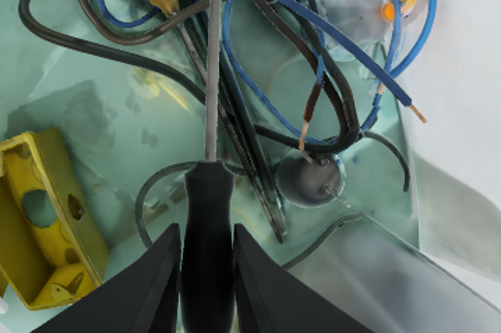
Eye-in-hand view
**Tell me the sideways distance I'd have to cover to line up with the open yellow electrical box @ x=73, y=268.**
10.1cm to the left.

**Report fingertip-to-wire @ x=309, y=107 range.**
7.9cm.

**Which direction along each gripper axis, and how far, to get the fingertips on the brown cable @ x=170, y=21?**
2.0cm to the left; 7.8cm up; 8.1cm forward.

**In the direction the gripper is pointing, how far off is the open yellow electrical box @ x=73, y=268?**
4.3cm.

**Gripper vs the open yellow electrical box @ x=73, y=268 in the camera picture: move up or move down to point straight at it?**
Down.

